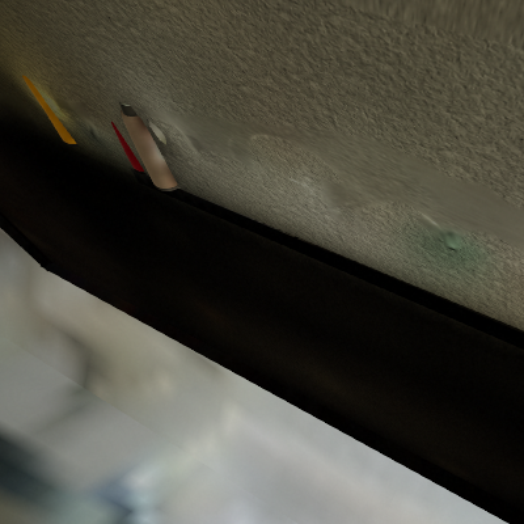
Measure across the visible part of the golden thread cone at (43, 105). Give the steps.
Real size ≈ 10.9 cm
Opposite edges: (22, 76), (73, 146)
Size in the image = sqrt((73 - 22)^2 + (146 - 76)^2) = 87 px
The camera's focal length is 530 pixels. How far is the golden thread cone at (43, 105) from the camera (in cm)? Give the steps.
Distance from the camera = focal length * real size / size in the image = 530 * 10.9 / 87 = 66.4 cm
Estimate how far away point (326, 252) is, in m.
0.580
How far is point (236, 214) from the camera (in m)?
0.621
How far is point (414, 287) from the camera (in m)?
0.544
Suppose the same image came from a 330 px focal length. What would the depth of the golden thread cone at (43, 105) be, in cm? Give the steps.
Distance from the camera = focal length * real size / size in the image = 330 * 10.9 / 87 = 41.3 cm
